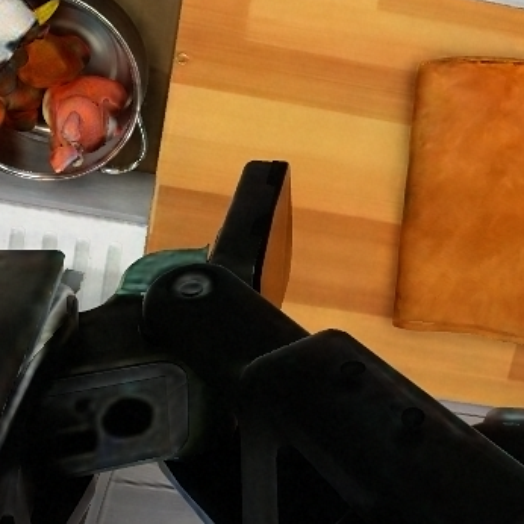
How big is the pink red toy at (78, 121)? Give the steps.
Real size ≈ 4.5 cm
Endpoints: (48, 126), (116, 115)
Size in the image = √((116 − 48)² + (126 − 115)²) = 69 px
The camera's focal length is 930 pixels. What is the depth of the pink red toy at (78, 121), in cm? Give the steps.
Depth = focal length × real size / size in the image = 930 × 4.5 / 69 = 60.7 cm
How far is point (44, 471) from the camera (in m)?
0.108
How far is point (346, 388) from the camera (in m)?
0.088
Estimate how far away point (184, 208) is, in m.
0.538
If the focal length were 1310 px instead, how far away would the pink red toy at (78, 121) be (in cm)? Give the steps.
Depth = focal length × real size / size in the image = 1310 × 4.5 / 69 = 85.4 cm
